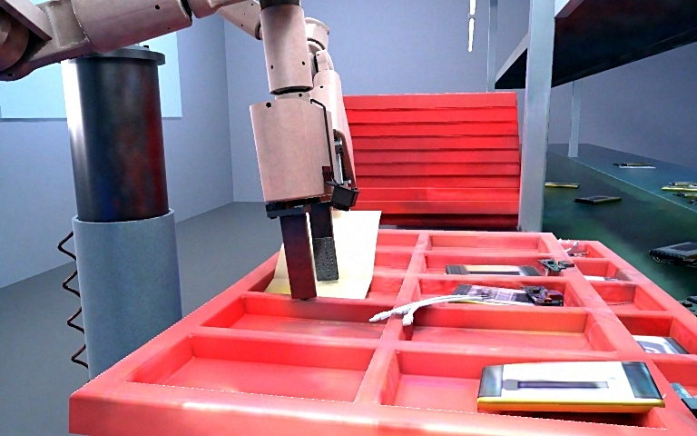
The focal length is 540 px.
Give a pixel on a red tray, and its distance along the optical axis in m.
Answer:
(452, 103), 1.049 m

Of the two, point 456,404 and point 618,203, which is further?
point 618,203

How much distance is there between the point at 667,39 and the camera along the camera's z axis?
1436 mm

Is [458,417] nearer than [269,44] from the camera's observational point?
Yes

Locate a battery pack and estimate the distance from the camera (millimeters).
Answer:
(598, 391), 345 millimeters

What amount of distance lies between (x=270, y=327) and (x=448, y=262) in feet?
0.951

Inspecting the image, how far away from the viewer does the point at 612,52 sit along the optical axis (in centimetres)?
173.8

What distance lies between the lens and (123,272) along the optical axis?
3.060ft

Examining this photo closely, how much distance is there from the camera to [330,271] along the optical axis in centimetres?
62.6

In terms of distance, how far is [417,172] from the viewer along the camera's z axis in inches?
43.08

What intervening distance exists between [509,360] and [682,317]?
0.840ft

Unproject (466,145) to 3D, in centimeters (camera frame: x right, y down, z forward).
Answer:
(23.5, -14.3, 106.5)

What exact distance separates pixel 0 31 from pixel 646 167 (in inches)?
91.56

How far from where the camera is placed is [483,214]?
3.624ft

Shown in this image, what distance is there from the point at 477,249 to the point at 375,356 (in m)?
0.453

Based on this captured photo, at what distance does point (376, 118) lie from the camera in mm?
1079

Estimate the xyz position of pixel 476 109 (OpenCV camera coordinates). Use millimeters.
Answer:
(251, -212, 1047)

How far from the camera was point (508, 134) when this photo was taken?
1.051 meters

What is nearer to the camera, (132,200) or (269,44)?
(269,44)
